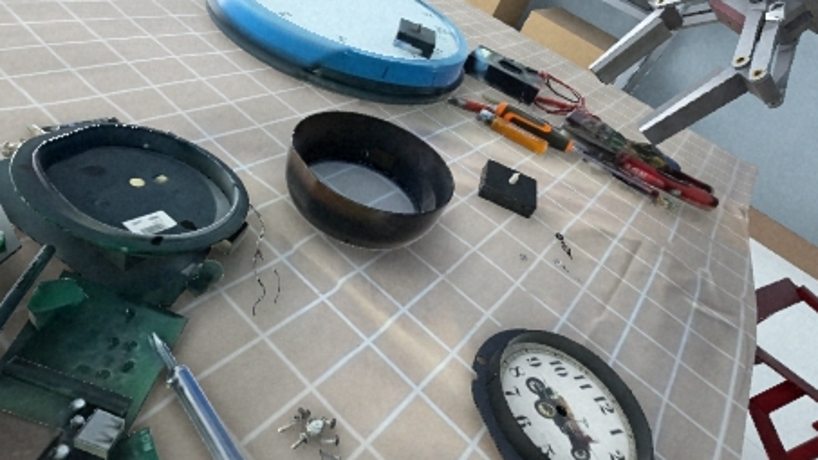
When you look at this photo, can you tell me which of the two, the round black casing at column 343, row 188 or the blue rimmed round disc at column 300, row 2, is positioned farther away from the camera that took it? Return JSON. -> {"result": "blue rimmed round disc"}
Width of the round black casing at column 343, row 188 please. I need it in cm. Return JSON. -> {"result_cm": 12.3}
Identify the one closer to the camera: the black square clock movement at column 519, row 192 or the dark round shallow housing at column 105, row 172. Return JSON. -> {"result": "dark round shallow housing"}
